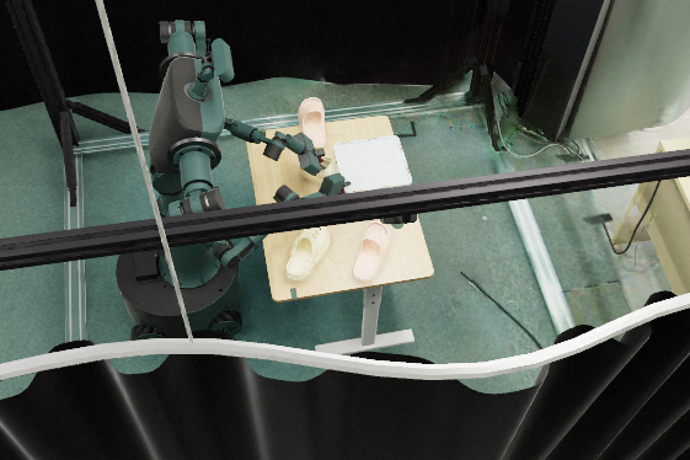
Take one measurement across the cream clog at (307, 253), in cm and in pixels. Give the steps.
True size ≈ 11.0 cm
Edge pixels: (294, 244), (318, 261)
Size in the image = √((318 − 294)² + (261 − 244)²) = 29 px
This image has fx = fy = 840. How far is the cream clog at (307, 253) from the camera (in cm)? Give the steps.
Distance = focal length × true size / size in the image = 840 × 11.0 / 29 = 318.6 cm
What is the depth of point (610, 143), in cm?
442.0
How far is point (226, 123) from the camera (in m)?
3.11
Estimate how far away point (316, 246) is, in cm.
306.6
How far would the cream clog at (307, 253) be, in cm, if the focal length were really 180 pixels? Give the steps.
Distance = focal length × true size / size in the image = 180 × 11.0 / 29 = 68.3 cm
